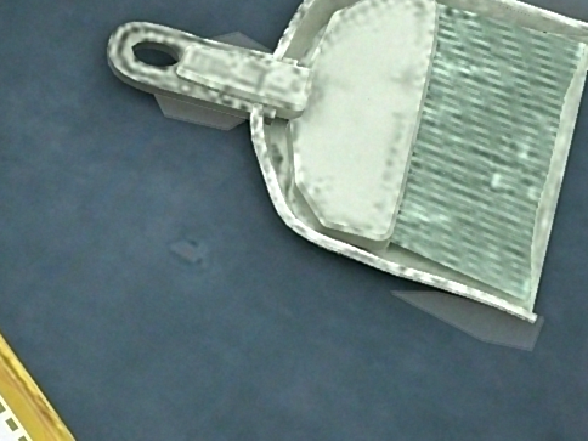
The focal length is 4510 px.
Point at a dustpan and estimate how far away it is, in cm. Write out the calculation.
Location: (365, 154)
Edges: (155, 98), (563, 173)
Apparent size = sqrt((563 - 155)^2 + (173 - 98)^2) = 415 px
Actual size ≈ 17.6 cm
Depth = focal length * actual size / apparent size = 4510 * 17.6 / 415 = 191.3 cm
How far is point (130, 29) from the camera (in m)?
1.911
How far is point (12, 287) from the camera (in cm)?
187.9
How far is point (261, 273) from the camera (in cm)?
188.7
